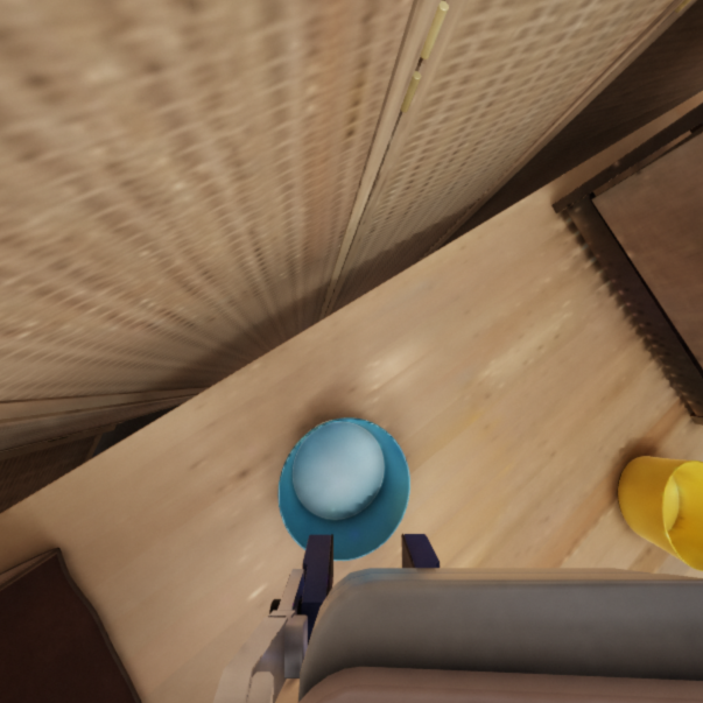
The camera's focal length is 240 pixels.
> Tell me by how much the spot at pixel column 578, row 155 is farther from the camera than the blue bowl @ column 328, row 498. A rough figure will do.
31 centimeters farther.
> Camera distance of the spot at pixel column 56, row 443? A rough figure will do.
The spot at pixel column 56, row 443 sits about 64 centimeters away.
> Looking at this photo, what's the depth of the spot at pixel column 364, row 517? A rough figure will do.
That's 24 centimeters.
